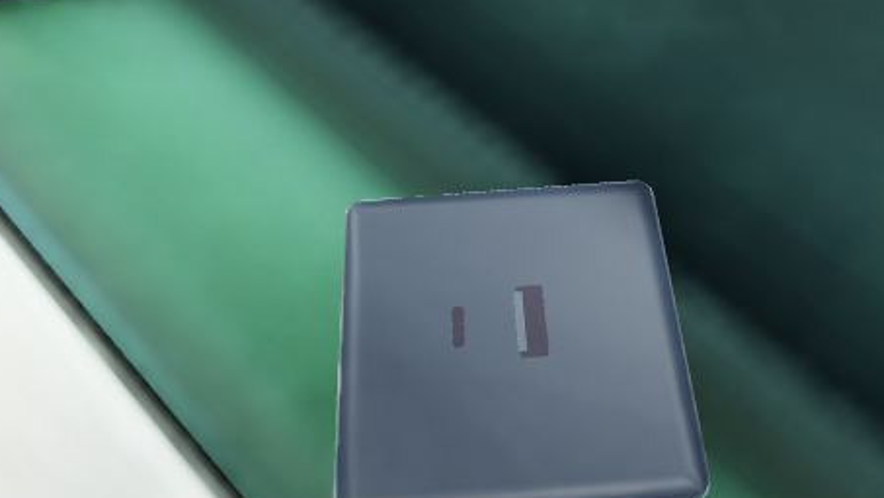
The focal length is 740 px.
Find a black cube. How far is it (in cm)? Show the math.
Location: (539, 327)
Edge pixels: (337, 376), (690, 376)
Apparent size = 690 - 337 = 353 px
Physical size ≈ 5.6 cm
Distance = focal length * physical size / apparent size = 740 * 5.6 / 353 = 11.7 cm
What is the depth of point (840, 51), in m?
0.228
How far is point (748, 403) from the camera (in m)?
0.174
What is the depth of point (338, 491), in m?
0.109
